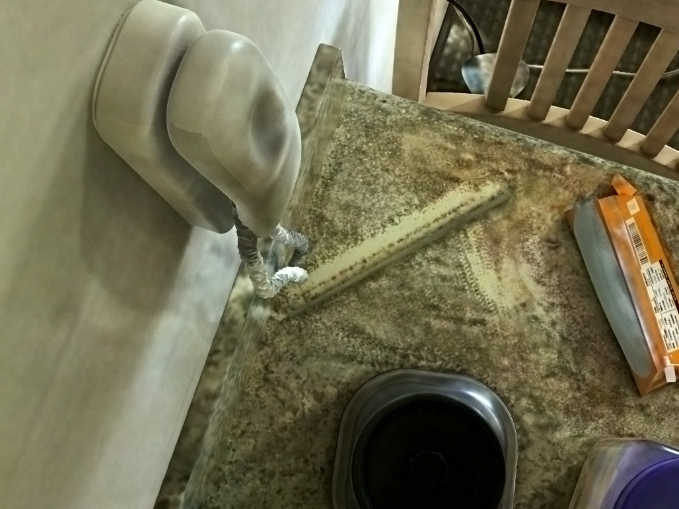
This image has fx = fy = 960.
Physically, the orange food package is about 16 cm in length.
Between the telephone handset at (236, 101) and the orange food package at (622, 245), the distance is 50 cm.
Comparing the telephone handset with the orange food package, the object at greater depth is the orange food package.
